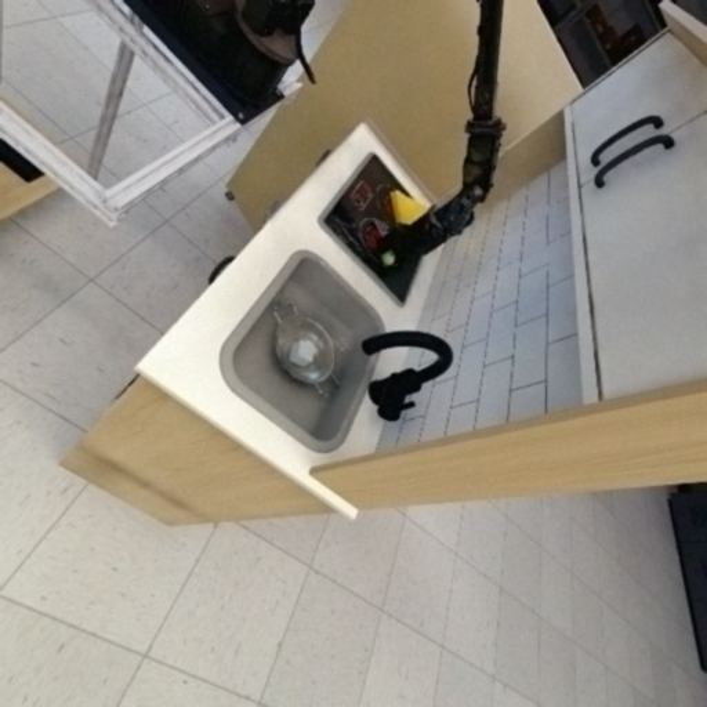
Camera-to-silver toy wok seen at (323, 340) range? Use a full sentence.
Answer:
The distance between the lens and the silver toy wok seen at (323, 340) is 57.0 centimeters.
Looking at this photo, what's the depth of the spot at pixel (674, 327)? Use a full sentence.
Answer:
Measured from the camera, the spot at pixel (674, 327) is 23.1 centimeters away.
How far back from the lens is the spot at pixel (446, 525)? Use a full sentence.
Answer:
The z-distance from the camera to the spot at pixel (446, 525) is 154.1 centimeters.
